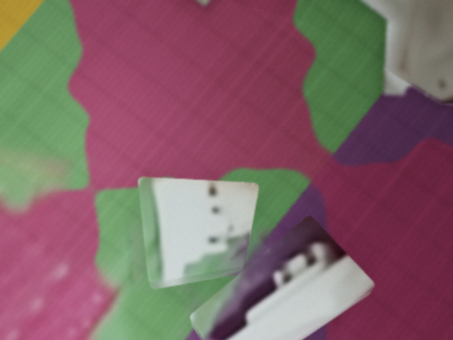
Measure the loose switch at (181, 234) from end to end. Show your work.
Real size: about 3.7 cm
Edges: (143, 232), (249, 238)
Size in pixels = sqrt((249 - 143)^2 + (238 - 232)^2) = 106 px
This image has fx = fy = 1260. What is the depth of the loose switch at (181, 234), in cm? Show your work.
Distance = focal length * real size / size in pixels = 1260 * 3.7 / 106 = 44.0 cm
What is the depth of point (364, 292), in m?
0.427
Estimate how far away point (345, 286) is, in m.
0.428
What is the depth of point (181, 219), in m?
0.435
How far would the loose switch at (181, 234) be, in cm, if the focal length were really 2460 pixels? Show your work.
Distance = focal length * real size / size in pixels = 2460 * 3.7 / 106 = 85.9 cm
